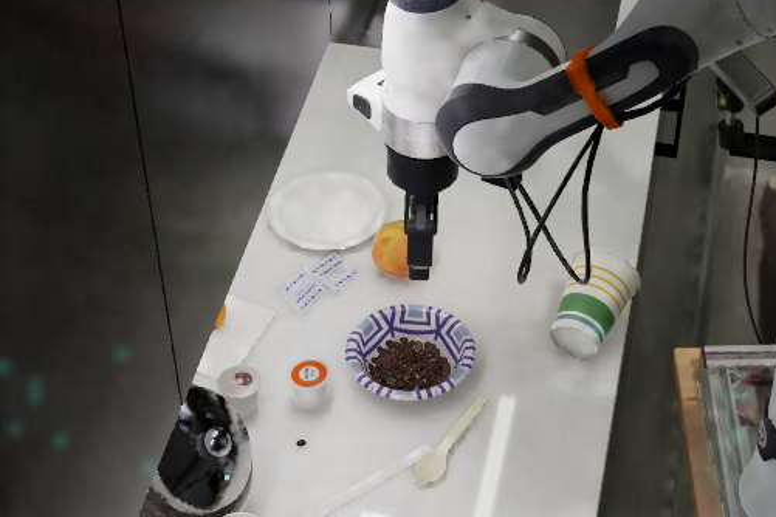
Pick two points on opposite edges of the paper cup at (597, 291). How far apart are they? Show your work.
Physical size ~ 13.4 cm
Edges: (559, 349), (622, 256)
Apparent size = sqrt((622 - 559)**2 + (349 - 256)**2) = 112 px
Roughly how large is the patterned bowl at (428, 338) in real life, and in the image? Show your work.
Physical size ~ 15.1 cm
Edges: (345, 352), (475, 352)
Apparent size = 475 - 345 = 130 px
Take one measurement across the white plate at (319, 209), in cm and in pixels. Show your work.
Physical size ~ 15.2 cm
Edges: (268, 210), (386, 210)
Apparent size = 386 - 268 = 118 px
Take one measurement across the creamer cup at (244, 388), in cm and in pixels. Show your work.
Physical size ~ 5.5 cm
Edges: (227, 368), (258, 405)
Apparent size = sqrt((258 - 227)**2 + (405 - 368)**2) = 48 px
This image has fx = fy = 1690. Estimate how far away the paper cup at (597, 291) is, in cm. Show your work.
Depth = focal length * physical size / apparent size = 1690 * 13.4 / 112 = 202.2 cm
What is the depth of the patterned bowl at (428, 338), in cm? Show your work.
Depth = focal length * physical size / apparent size = 1690 * 15.1 / 130 = 196.3 cm
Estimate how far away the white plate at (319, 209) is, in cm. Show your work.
Depth = focal length * physical size / apparent size = 1690 * 15.2 / 118 = 217.7 cm
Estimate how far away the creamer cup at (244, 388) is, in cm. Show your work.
Depth = focal length * physical size / apparent size = 1690 * 5.5 / 48 = 193.6 cm
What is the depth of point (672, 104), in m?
2.841
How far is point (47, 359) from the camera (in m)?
0.890
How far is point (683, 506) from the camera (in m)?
2.936
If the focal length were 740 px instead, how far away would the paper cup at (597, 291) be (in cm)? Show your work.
Depth = focal length * physical size / apparent size = 740 * 13.4 / 112 = 88.5 cm
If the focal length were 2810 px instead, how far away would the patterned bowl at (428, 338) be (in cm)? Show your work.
Depth = focal length * physical size / apparent size = 2810 * 15.1 / 130 = 326.4 cm
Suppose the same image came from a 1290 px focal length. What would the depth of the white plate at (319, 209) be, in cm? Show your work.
Depth = focal length * physical size / apparent size = 1290 * 15.2 / 118 = 166.2 cm
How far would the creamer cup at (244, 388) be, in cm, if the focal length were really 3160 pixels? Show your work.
Depth = focal length * physical size / apparent size = 3160 * 5.5 / 48 = 362.1 cm
